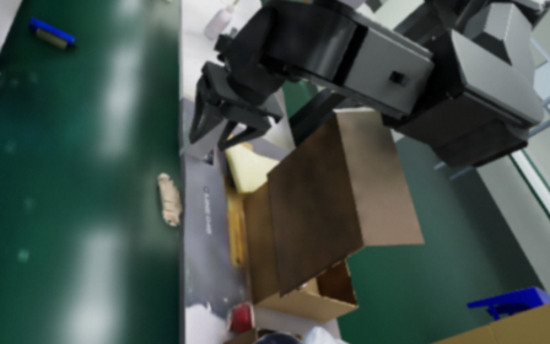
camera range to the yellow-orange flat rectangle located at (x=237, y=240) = 68 centimetres
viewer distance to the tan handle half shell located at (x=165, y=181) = 66 centimetres
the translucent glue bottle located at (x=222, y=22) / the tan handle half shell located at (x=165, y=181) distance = 48 centimetres
